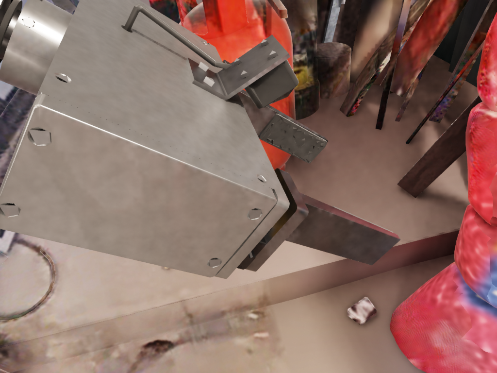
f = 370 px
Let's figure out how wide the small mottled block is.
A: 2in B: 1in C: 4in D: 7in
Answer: A
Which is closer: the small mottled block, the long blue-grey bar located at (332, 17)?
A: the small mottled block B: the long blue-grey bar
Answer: A
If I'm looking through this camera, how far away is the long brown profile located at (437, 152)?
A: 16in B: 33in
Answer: B
